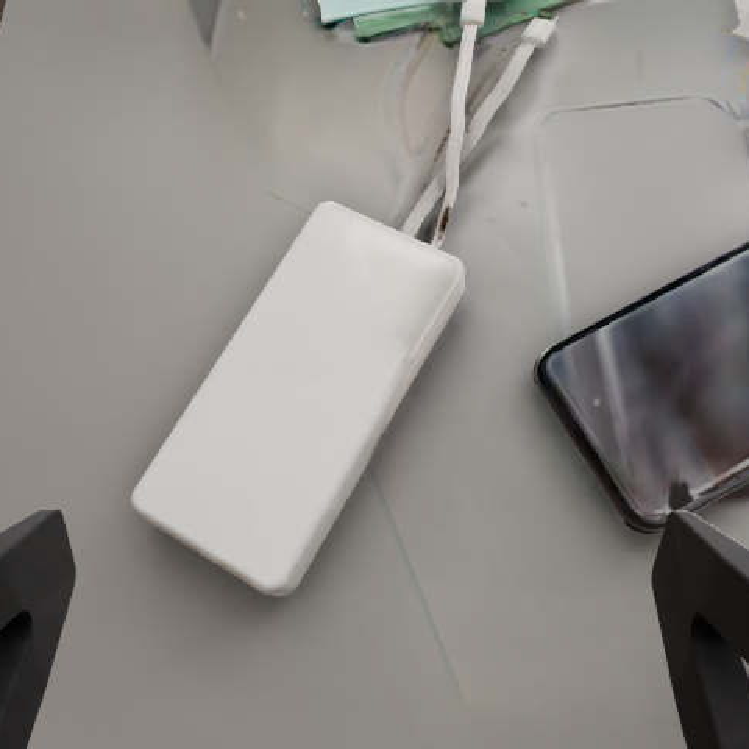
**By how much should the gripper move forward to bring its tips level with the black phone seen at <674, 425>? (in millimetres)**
Roughly 146 millimetres.

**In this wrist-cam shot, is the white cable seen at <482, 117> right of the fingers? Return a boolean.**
true

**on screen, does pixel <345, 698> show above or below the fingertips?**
Pixel <345, 698> appears below the fingertips in the camera image.

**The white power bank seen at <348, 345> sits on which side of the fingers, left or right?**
Left!

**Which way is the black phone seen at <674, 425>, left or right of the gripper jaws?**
I'm going with right.

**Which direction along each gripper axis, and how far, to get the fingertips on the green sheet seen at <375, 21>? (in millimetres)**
In the end effector's own frame, reaching the green sheet seen at <375, 21> takes a move of 5 millimetres to the left, 35 millimetres up and 314 millimetres forward.

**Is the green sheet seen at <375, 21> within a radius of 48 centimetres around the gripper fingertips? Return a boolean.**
true

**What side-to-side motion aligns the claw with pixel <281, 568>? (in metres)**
It's 0.03 metres to the left.

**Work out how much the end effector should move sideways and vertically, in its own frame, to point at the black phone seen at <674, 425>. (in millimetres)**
Go 108 millimetres to the right and 80 millimetres down.

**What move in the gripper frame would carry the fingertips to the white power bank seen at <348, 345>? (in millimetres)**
In the end effector's own frame, reaching the white power bank seen at <348, 345> takes a move of 11 millimetres to the left, 60 millimetres down and 167 millimetres forward.

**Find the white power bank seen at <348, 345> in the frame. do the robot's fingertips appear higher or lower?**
In the frame, the robot's fingertips appear lower than the white power bank seen at <348, 345>.

